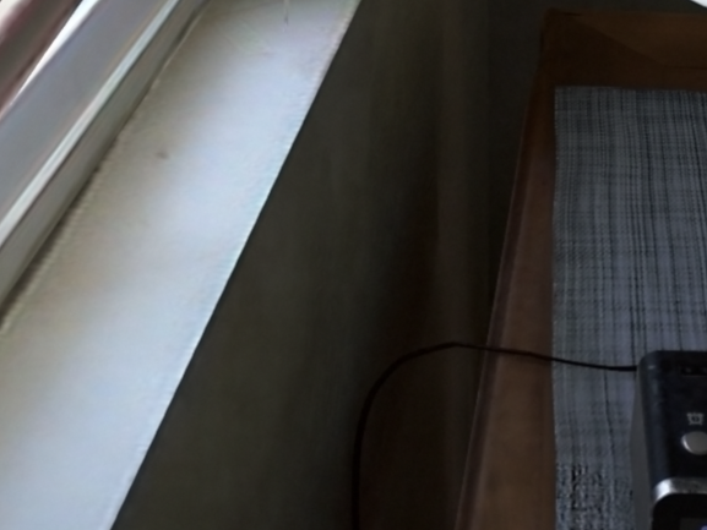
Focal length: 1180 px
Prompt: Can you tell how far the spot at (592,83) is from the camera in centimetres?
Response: Approx. 73 centimeters

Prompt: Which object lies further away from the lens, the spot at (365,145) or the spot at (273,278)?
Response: The spot at (365,145)

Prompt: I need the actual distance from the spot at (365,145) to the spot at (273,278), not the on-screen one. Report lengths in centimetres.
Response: Approx. 17 centimeters

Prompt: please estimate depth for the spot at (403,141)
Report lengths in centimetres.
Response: Approx. 72 centimeters

